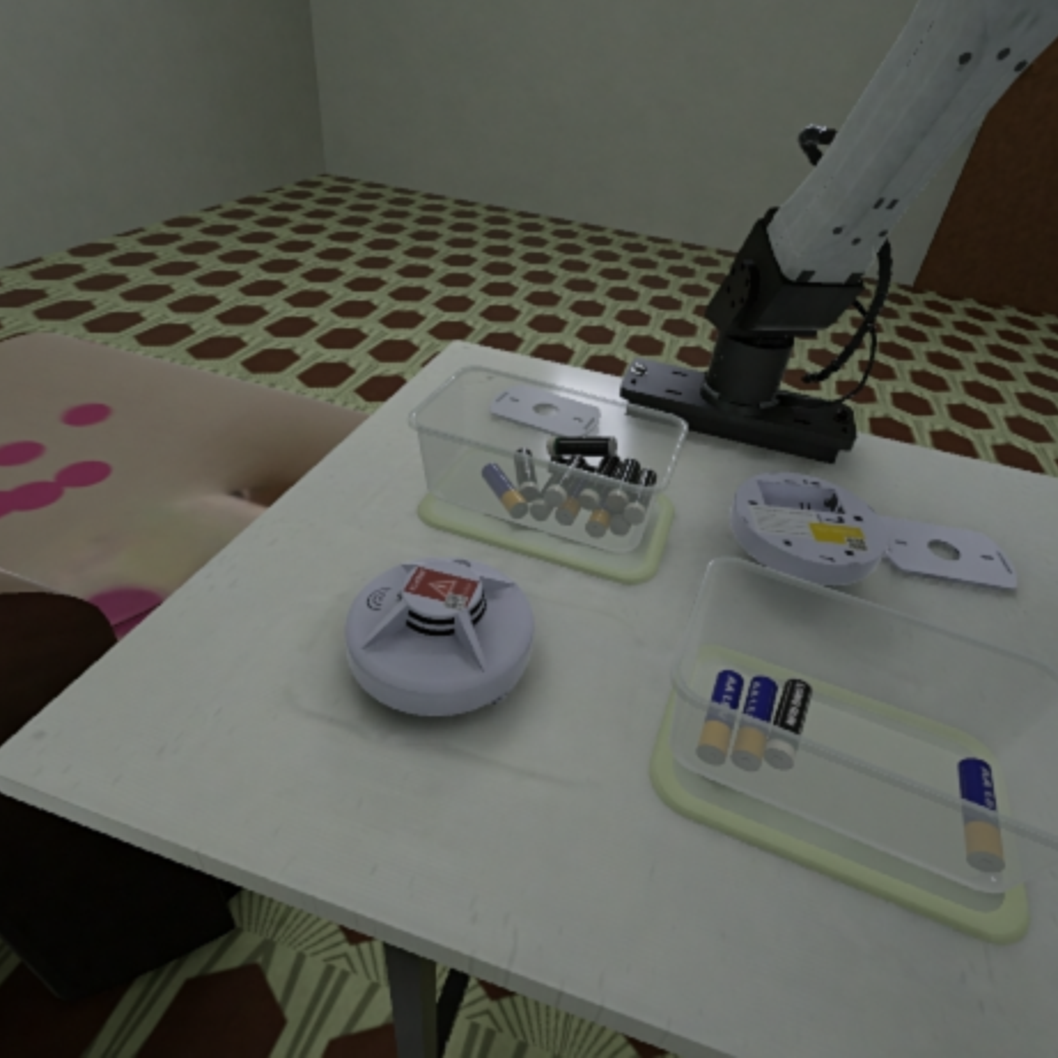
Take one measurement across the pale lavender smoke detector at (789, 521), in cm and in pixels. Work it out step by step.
Real size ≈ 9.4 cm
Edge pixels: (732, 502), (883, 553)
Size in the image = √((883 − 732)² + (553 − 502)²) = 159 px
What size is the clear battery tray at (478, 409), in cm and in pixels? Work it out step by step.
Real size ≈ 16.9 cm
Edge pixels: (408, 413), (665, 490)
Size in the image = √((665 − 408)² + (490 − 413)²) = 268 px
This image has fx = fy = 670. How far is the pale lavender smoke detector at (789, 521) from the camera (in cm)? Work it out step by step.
Depth = focal length × real size ÷ size in the image = 670 × 9.4 ÷ 159 = 39.6 cm
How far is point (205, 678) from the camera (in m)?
0.326
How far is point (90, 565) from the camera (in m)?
1.060
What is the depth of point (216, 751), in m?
0.297
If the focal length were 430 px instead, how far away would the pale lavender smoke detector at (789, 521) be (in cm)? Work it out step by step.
Depth = focal length × real size ÷ size in the image = 430 × 9.4 ÷ 159 = 25.4 cm
